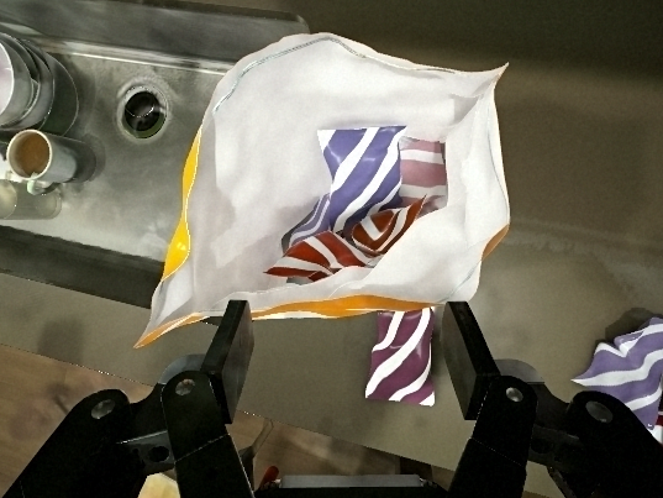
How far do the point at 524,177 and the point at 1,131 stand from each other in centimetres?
90.3

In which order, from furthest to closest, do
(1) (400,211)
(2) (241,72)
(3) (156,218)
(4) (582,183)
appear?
(3) (156,218), (4) (582,183), (1) (400,211), (2) (241,72)

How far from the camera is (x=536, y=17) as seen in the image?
41.0 centimetres

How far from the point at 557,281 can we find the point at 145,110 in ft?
2.424

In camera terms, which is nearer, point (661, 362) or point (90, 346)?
point (661, 362)

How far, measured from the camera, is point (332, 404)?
0.463 m

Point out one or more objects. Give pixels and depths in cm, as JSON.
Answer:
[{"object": "mug", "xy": [45, 160], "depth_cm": 68.9}, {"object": "glass", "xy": [9, 194], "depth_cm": 72.9}, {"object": "purple striped snack packet", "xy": [635, 360], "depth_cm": 37.0}]

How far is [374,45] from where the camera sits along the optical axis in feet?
1.452

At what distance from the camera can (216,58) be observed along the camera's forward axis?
668mm

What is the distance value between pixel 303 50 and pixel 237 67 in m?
0.037

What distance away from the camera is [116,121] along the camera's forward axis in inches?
29.63

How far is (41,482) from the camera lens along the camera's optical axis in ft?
0.275

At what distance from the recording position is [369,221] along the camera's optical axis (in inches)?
15.10

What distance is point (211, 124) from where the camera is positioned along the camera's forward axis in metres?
0.219

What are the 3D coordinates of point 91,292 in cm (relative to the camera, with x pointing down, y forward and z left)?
(5.6, 53.0, 31.6)

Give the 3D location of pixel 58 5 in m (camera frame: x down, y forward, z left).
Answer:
(-0.364, 0.583, 0.406)

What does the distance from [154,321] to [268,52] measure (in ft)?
0.520

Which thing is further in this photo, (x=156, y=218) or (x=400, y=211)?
(x=156, y=218)
